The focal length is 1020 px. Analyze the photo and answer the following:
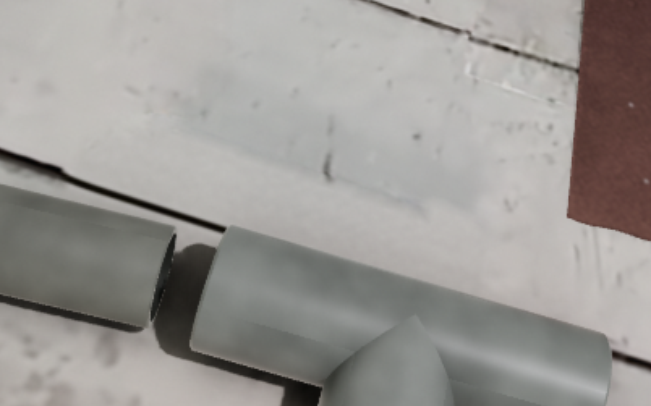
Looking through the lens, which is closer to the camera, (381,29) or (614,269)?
(614,269)

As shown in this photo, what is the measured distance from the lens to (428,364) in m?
0.198

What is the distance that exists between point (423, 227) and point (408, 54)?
0.053 meters

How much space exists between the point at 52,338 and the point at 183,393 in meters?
0.029

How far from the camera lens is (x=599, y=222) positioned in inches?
9.96

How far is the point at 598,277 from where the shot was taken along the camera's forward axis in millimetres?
245

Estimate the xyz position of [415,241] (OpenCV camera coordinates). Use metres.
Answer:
(0.021, 0.009, 0.242)

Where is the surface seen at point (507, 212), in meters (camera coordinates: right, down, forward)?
(0.045, 0.002, 0.250)

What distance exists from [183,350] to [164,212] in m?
0.033

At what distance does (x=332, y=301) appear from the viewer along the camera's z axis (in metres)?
0.201

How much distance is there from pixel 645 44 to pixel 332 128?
3.90 inches

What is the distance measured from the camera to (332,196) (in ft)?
0.804

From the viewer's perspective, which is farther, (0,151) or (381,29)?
(381,29)

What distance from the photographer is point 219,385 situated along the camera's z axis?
21.7 centimetres

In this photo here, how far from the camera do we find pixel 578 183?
258 mm

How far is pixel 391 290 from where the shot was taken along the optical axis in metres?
0.205

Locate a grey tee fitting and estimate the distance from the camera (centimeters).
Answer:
[429,340], 20.1 centimeters
